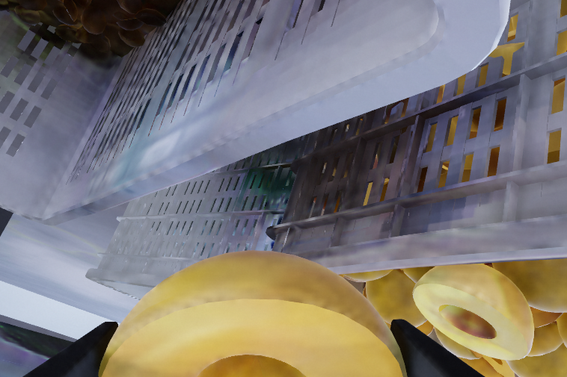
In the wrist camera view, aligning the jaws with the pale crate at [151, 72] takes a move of 9.3cm to the left and 0.1cm up.
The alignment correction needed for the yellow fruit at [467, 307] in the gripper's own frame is 11.5cm to the right and 9.7cm down.
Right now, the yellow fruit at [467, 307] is 20.0cm from the gripper tips.
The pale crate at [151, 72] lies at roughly 40.7cm from the camera.
